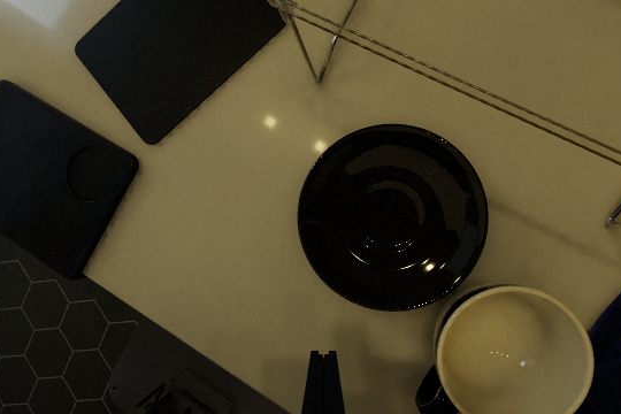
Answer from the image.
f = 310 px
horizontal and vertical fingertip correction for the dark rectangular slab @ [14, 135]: 33.6cm to the left / 13.9cm up.
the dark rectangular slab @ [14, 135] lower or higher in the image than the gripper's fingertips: Higher.
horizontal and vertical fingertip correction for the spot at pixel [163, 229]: 16.7cm to the left / 4.0cm up.
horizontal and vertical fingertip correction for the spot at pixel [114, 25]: 22.7cm to the left / 25.6cm up.
